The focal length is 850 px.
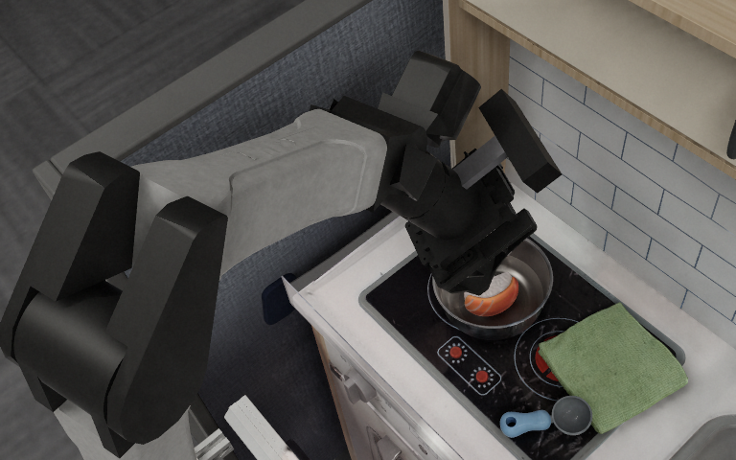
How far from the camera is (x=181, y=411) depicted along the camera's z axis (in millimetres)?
456

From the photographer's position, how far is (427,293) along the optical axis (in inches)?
35.58

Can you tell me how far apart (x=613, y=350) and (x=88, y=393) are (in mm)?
560

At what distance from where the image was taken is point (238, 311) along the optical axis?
1018mm

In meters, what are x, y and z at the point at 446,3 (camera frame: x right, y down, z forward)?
(0.067, -0.196, 0.736)

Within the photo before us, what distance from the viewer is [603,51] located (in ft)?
2.068

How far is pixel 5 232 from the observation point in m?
1.873

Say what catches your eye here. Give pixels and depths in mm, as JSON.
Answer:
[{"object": "green cloth", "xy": [601, 345], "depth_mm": 836}, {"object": "blue-handled scoop", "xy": [576, 413], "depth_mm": 800}]

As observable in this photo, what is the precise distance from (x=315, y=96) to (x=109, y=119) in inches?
51.40

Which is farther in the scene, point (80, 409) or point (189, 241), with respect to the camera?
point (80, 409)

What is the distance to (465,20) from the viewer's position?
0.761 meters

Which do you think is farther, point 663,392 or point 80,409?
point 663,392

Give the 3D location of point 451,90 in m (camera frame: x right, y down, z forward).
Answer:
(0.065, -0.109, 0.664)

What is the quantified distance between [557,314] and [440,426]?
170 mm

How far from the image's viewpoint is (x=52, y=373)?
430 millimetres

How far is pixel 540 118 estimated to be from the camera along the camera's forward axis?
863 mm

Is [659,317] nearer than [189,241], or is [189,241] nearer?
[189,241]

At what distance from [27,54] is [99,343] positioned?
2031 millimetres
